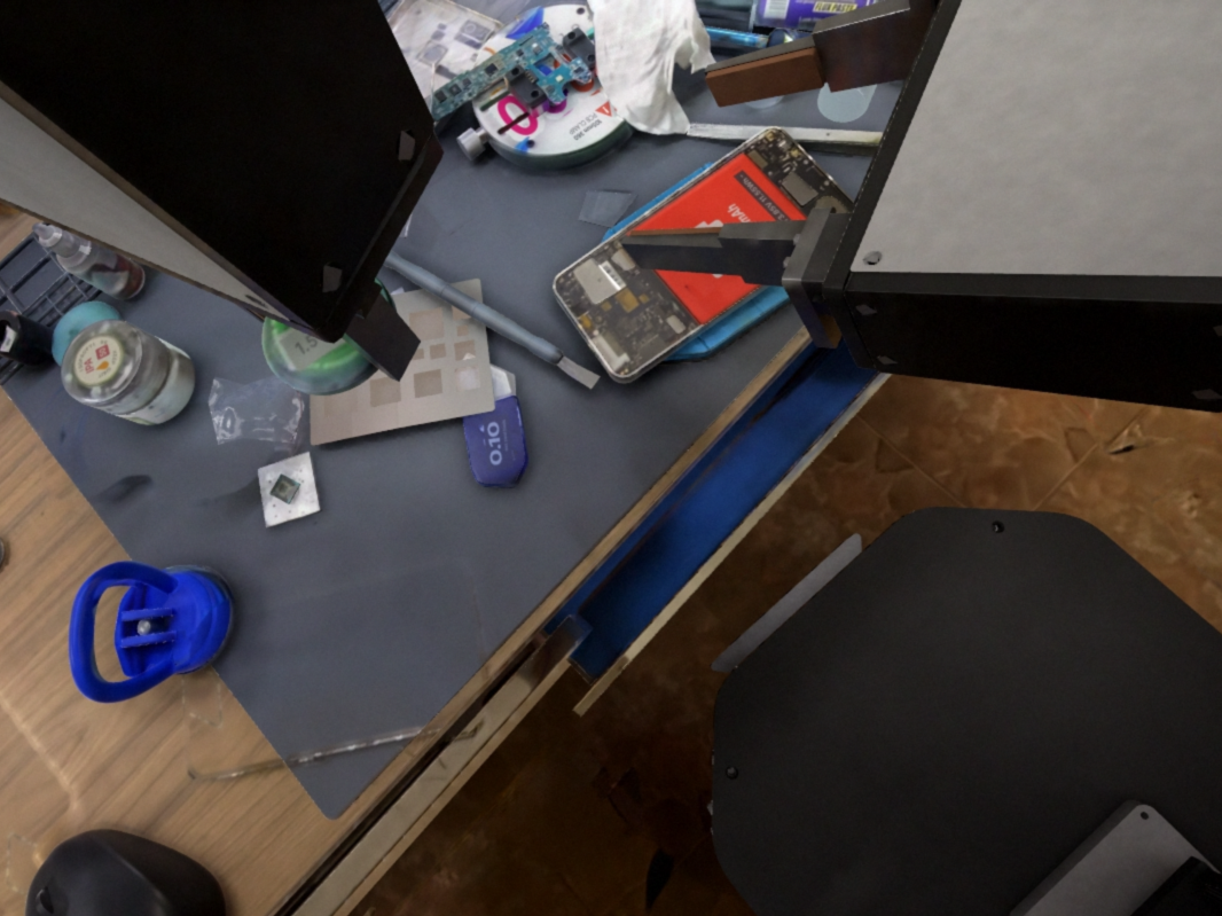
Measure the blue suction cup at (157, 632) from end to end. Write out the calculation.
Real size ≈ 7.4 cm
Opposite edges: (68, 632), (232, 632)
Size in pixels = 232 − 68 = 164 px
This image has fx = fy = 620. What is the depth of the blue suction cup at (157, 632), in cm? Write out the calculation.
Distance = focal length × real size ÷ size in pixels = 620 × 7.4 ÷ 164 = 28.0 cm
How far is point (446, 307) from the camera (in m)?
0.349
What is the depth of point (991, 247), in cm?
14.3
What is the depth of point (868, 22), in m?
0.208
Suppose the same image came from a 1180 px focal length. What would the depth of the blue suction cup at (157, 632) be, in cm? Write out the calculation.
Distance = focal length × real size ÷ size in pixels = 1180 × 7.4 ÷ 164 = 53.2 cm
